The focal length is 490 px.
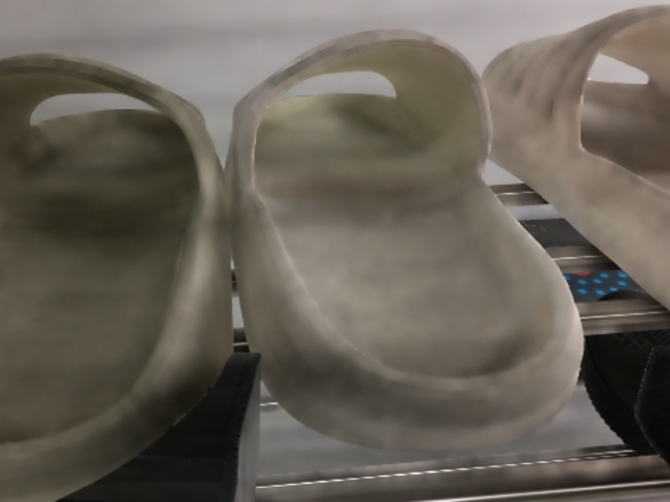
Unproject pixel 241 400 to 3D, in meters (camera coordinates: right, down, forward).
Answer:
(-0.017, 0.027, 0.086)

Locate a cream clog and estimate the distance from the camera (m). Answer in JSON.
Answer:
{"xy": [411, 355], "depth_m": 0.131}

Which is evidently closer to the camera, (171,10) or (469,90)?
(469,90)

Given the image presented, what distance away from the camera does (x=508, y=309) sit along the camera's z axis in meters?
0.145

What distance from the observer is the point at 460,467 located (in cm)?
28.4

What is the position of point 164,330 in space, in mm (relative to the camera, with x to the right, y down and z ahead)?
(-40, 19, 110)

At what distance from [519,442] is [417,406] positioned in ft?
1.075

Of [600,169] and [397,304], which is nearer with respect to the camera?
[397,304]

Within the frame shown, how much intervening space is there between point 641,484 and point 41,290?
0.173 metres

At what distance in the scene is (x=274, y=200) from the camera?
0.671ft

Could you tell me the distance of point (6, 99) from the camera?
0.188 m

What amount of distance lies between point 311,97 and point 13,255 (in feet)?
0.669

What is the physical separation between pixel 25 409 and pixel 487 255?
14.2 centimetres

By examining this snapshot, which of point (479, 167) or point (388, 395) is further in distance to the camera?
point (479, 167)

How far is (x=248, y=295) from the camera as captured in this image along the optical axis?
15.2 centimetres

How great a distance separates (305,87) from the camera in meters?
0.496

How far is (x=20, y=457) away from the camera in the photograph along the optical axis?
3.32 inches

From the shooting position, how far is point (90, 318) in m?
0.135
